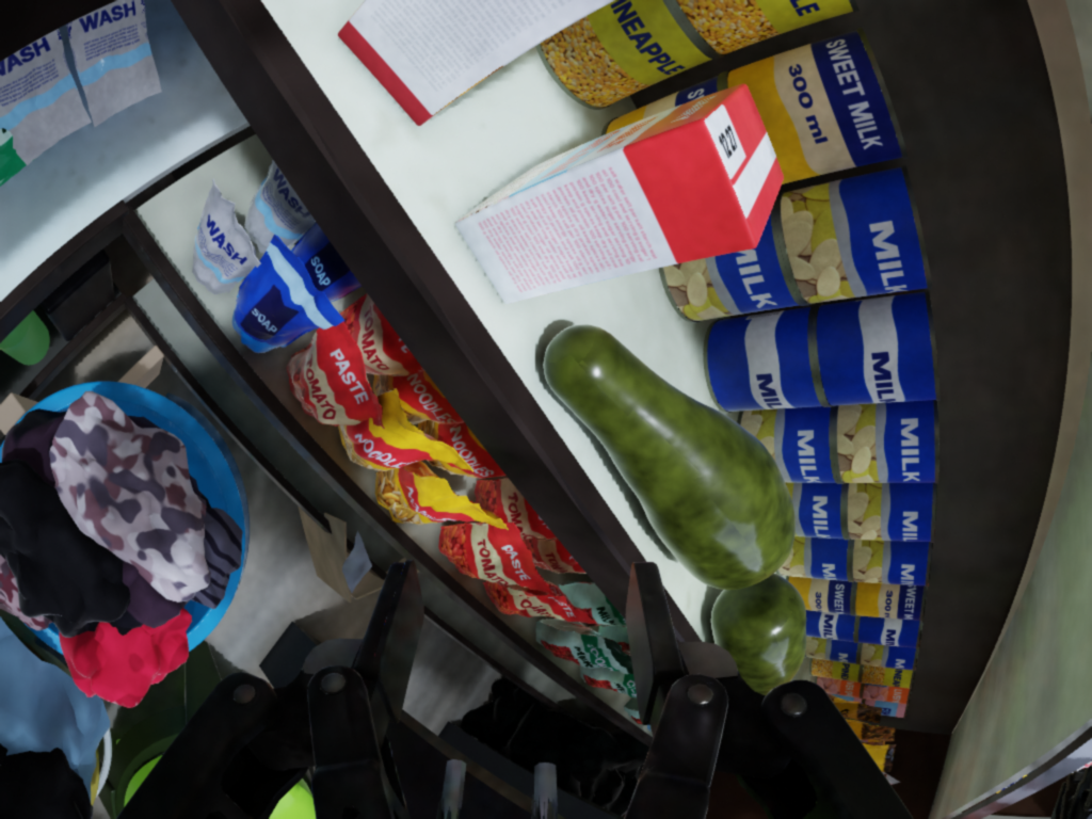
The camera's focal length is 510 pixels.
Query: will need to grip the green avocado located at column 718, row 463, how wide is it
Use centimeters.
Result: 5.5
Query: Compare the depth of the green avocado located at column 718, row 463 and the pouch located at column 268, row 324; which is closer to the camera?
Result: green avocado
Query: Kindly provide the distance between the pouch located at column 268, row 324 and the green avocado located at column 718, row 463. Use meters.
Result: 0.317
